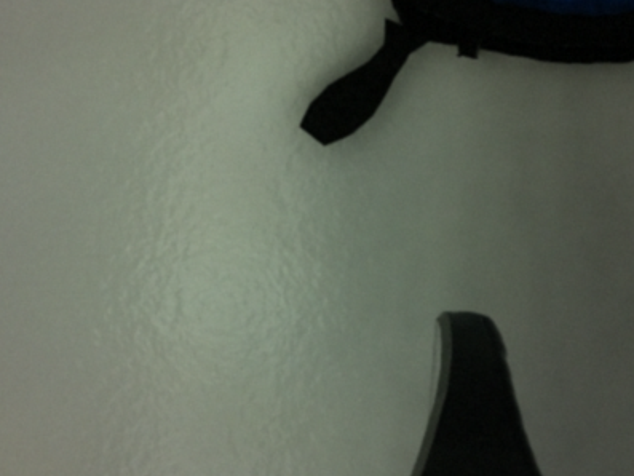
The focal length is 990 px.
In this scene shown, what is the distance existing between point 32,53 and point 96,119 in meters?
0.02

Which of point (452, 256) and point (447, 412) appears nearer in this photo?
point (447, 412)

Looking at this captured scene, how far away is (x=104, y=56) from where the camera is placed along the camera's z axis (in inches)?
9.81

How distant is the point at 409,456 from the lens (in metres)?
0.27

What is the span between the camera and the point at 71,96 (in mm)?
250

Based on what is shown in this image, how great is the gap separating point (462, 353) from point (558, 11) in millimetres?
155

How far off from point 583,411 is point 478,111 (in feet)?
0.28

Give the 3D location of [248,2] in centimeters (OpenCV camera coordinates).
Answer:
(-1.7, -5.9, 24.9)

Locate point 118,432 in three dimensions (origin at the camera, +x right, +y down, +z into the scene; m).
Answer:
(-0.052, 0.051, 0.261)

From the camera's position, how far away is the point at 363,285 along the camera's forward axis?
25.9 centimetres

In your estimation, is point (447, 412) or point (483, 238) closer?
point (447, 412)

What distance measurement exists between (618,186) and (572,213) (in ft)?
0.05

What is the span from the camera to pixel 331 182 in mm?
255

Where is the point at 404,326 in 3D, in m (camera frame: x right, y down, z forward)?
(0.023, 0.023, 0.260)

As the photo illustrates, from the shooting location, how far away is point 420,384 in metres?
0.26

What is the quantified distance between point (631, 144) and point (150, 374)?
13.9 cm

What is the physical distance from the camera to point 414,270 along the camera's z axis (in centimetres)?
25.9

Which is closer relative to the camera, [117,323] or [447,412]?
[447,412]

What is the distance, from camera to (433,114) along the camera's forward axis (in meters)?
0.25

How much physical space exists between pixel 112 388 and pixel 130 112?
72mm

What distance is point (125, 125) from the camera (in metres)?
0.25
